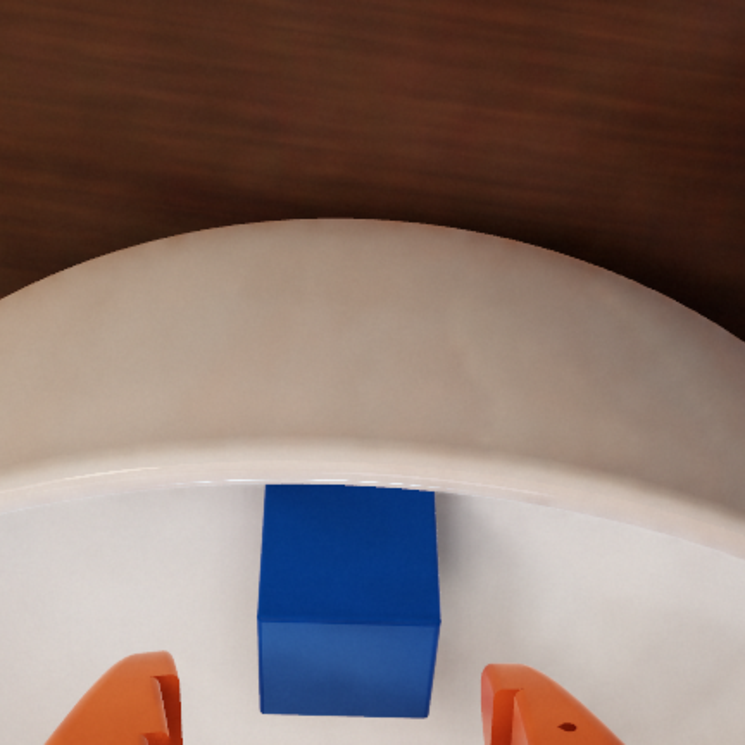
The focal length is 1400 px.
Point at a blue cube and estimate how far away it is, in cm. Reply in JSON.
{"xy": [361, 559], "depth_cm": 15.0}
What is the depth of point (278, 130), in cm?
13.7
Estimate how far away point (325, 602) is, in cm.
14.6
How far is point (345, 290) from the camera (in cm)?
10.7
